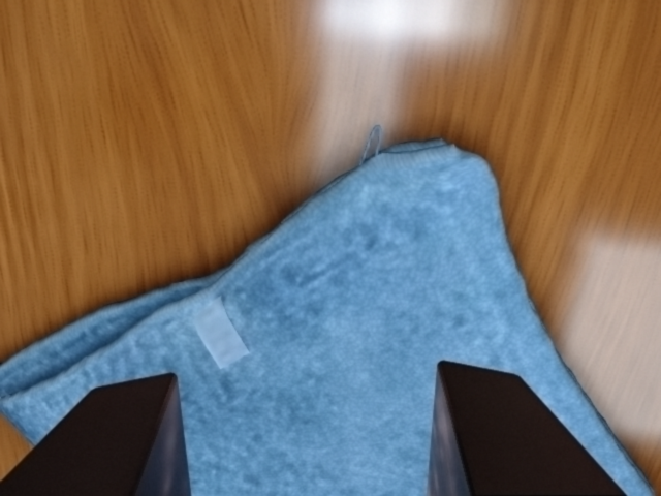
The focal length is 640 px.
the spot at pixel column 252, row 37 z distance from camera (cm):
14.2
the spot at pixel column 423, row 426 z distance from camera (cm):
17.6
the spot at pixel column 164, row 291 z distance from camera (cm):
16.9
